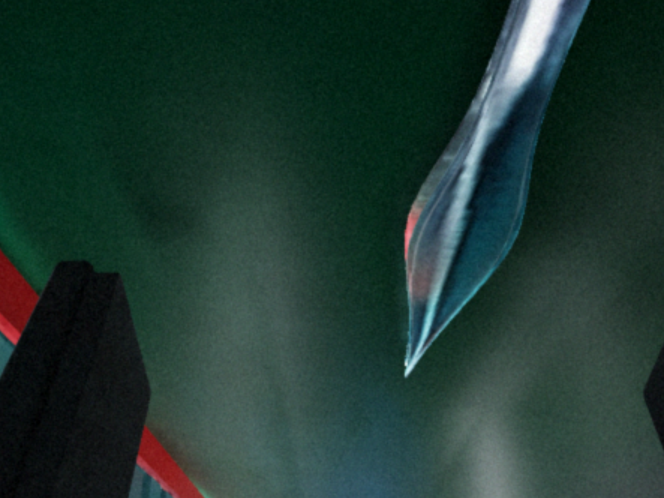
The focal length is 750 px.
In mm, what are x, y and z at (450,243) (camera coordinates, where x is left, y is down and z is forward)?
(-15, -1, 98)

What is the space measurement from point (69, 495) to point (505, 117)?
5.5cm

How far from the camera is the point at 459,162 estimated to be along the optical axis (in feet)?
0.275

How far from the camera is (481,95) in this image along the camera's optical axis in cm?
7.8

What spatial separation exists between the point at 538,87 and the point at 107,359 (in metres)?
0.052

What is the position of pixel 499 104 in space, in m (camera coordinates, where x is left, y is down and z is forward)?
(-0.017, -0.015, 0.075)

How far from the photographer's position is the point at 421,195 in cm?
9.5

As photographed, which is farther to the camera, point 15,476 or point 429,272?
point 429,272

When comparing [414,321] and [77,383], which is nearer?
[77,383]

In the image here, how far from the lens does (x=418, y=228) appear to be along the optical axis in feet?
0.314

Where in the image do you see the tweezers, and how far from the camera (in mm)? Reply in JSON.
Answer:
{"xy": [481, 227], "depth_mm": 95}

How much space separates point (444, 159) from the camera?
0.088 meters

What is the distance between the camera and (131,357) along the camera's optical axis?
0.088m

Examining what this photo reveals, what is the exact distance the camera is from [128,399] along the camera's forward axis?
8.7 centimetres

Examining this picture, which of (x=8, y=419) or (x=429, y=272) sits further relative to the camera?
(x=429, y=272)

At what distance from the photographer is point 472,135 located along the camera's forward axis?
8.0 centimetres

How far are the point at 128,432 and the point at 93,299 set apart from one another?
1.7 cm
